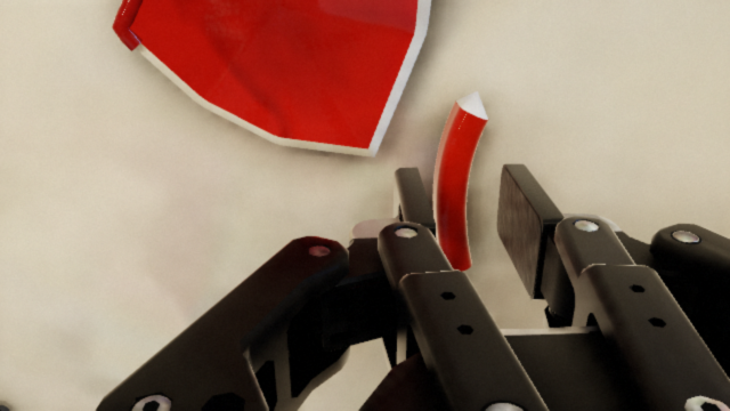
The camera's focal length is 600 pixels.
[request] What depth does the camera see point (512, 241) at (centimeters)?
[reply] 15.9 centimeters
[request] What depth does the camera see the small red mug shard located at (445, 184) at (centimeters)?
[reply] 17.2 centimeters
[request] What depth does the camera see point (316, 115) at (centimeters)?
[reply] 16.8 centimeters
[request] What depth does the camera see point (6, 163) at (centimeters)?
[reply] 17.9 centimeters
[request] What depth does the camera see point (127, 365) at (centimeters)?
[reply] 21.0 centimeters
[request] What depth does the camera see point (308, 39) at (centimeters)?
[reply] 16.2 centimeters
